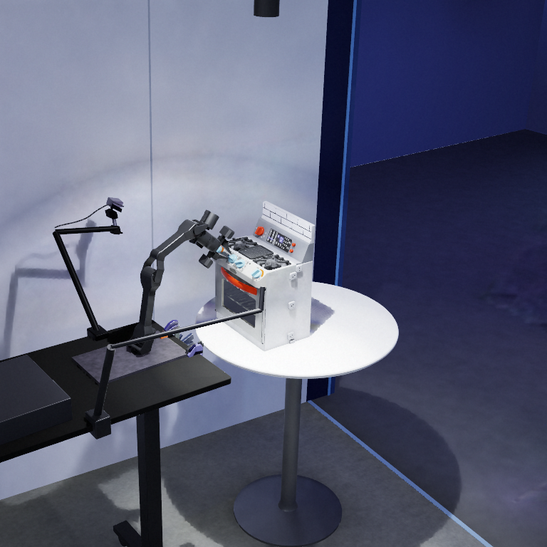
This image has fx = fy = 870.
**Question:** From where this photo was taken, how far away is the point at <77, 493>?
**Answer:** 4.40 metres

**Question:** How far into the scene is the point at <224, 147>, counting from the camera?
**Answer:** 4.28 metres

**Question:** I want to know how far the point at <301, 11> is from the camera.
**Answer:** 4.22 metres

**Question:** how far away is the point at <238, 174> from the camera in this shot
**Answer:** 4.38 metres

**Question:** Work out how far the point at <153, 233> is from the camera's viewpoint.
**Answer:** 4.24 metres

**Question:** Can you tell if the point at <183, 298> is more than 3.5 metres away from the camera? True or false?
**Answer:** True

**Question:** How far is the point at <249, 212> from where the picture was taken?
**Answer:** 4.50 metres

**Question:** The point at <301, 11> to the point at <183, 298>, how far?
**Answer:** 1.55 metres

